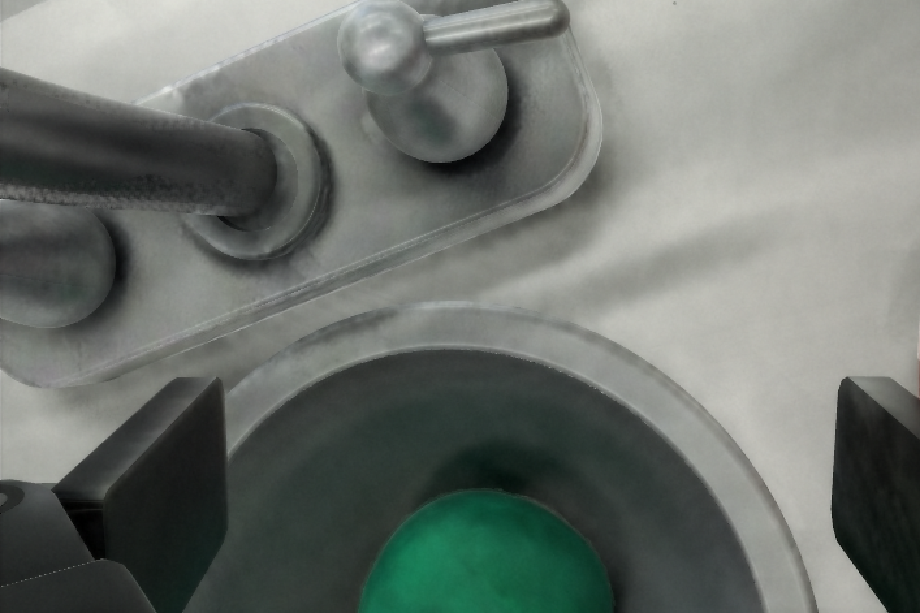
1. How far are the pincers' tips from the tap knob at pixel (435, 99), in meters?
0.070
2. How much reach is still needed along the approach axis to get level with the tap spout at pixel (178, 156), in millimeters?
46
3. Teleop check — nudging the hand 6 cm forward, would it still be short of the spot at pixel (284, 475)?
Yes
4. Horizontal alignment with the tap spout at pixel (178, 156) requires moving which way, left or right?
left
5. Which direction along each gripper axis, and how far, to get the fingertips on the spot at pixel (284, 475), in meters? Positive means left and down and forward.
(0.063, 0.058, 0.119)
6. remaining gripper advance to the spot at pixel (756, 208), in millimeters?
82
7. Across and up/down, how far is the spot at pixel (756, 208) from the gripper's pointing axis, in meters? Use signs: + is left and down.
(-0.053, -0.020)
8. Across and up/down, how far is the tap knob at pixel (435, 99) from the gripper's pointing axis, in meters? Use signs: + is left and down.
(0.016, -0.045)
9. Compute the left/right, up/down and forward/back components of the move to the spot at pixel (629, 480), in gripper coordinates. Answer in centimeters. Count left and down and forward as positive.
(-3.1, 6.0, 12.0)
